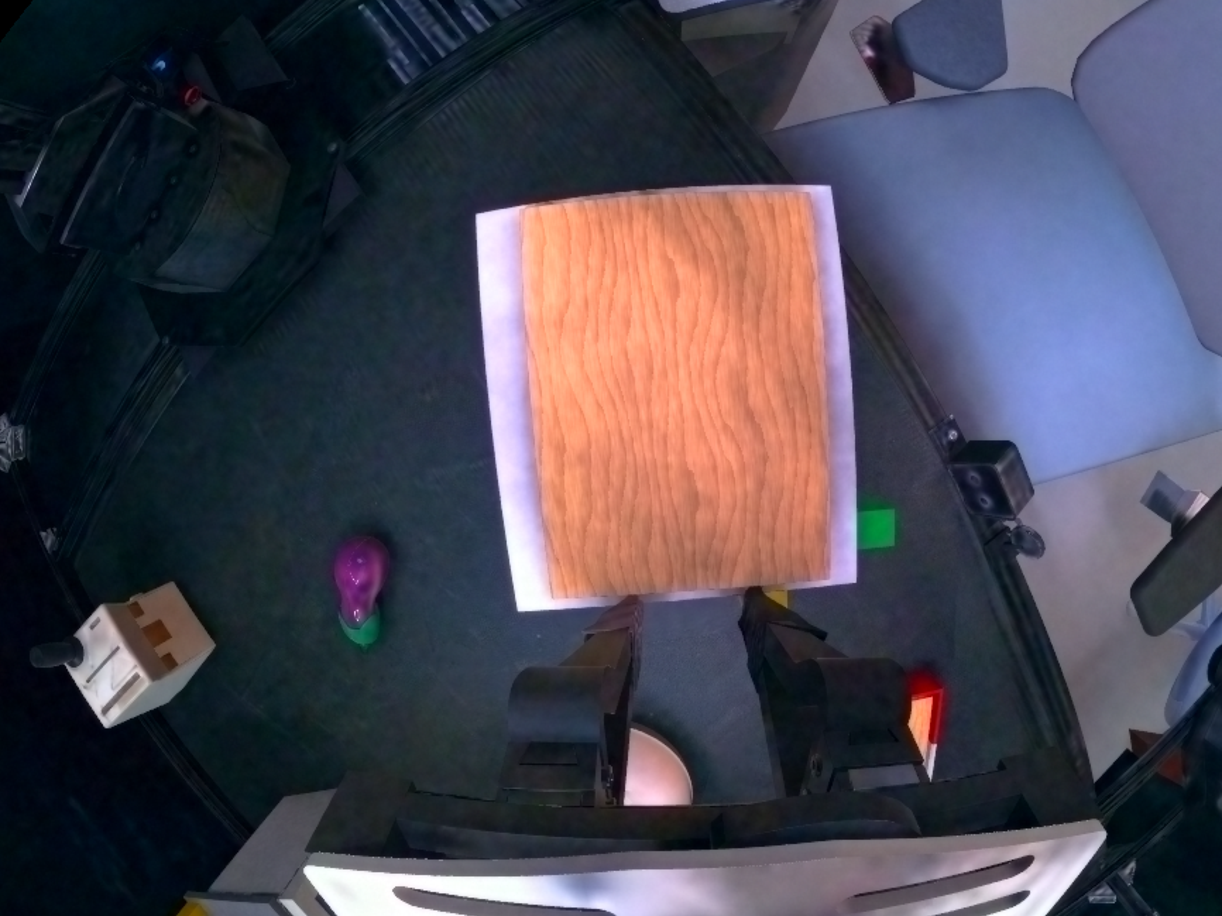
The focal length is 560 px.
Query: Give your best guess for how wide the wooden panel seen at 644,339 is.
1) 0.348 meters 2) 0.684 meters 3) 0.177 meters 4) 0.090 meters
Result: 4) 0.090 meters
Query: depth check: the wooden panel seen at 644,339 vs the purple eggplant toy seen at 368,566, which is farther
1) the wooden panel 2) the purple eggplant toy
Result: 2) the purple eggplant toy
